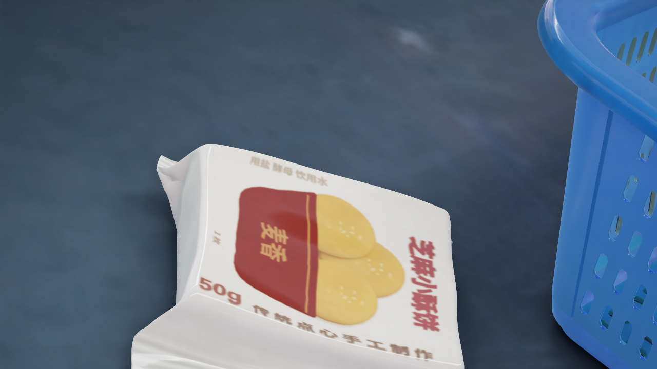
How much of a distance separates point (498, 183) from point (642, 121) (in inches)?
5.91

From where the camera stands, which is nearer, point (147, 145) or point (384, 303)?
point (384, 303)

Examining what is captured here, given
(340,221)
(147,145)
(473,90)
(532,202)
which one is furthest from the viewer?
(473,90)

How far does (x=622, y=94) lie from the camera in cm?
51.5

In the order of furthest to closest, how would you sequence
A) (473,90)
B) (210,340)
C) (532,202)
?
(473,90)
(532,202)
(210,340)

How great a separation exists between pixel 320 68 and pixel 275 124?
47mm

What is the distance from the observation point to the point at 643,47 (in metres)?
0.586

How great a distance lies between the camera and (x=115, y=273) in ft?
1.812

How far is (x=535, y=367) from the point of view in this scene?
0.582m

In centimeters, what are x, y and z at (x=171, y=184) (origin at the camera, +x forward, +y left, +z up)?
(57.1, 4.7, 0.0)

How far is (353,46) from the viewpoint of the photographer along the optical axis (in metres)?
0.702

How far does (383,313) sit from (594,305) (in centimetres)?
8.0

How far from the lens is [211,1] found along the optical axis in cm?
69.5

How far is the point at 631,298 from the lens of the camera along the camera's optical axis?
566 millimetres

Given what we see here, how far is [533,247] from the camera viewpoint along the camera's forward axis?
634mm

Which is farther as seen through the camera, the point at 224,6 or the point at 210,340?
the point at 224,6

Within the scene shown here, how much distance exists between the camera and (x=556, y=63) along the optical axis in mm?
528

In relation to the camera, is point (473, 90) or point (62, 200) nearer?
point (62, 200)

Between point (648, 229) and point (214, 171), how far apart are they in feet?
0.413

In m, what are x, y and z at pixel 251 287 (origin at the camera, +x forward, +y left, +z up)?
(0.520, 0.021, -0.028)

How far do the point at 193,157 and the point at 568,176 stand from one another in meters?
0.111

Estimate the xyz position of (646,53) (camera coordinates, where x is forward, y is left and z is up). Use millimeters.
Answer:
(590, -98, 41)
